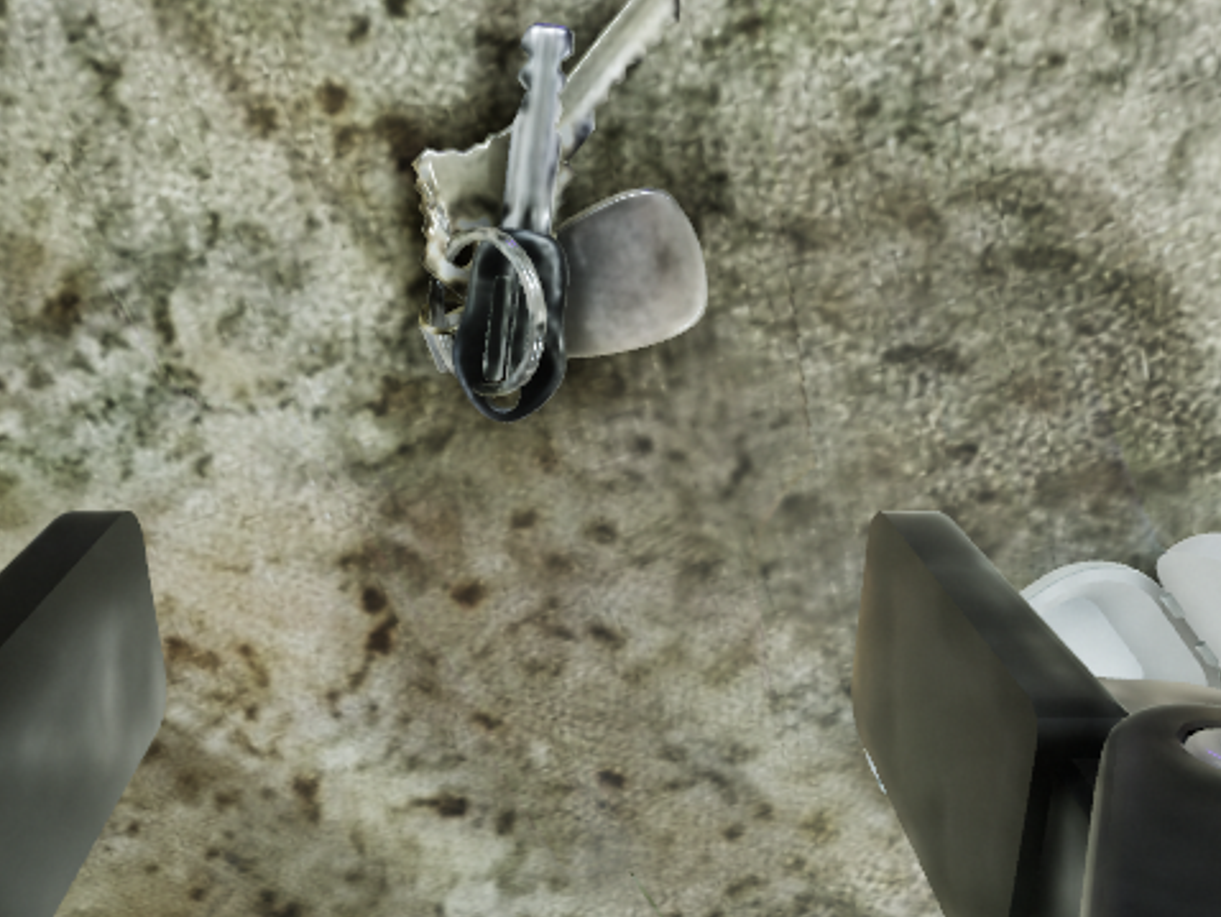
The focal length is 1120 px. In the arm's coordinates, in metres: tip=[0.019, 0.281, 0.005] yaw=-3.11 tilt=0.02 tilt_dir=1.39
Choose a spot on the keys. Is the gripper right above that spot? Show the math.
Keys: at (583, 289)
Where the gripper would land: (519, 385)
Error right in the image: about 0.010 m
Error up in the image: about 0.012 m
Image right, in the arm's axes = (cos(yaw), sin(yaw)) = (cos(-3.11), sin(-3.11)) = (-1.000, -0.032)
Image up, in the arm's axes = (-sin(yaw), cos(yaw)) = (0.032, -1.000)
Move = error right * image right + error up * image up = 0.010 * (-1.000, -0.032) + 0.012 * (0.032, -1.000) = (-0.010, -0.012) m
New position = tip + move = (0.019, 0.281) + (-0.010, -0.012) = (0.009, 0.269) m
Length of the move = sqrt((-0.010)^2 + (-0.012)^2) = 0.016 m
Lined up (within 0.02 m)? 0.016 < 0.02, so yes
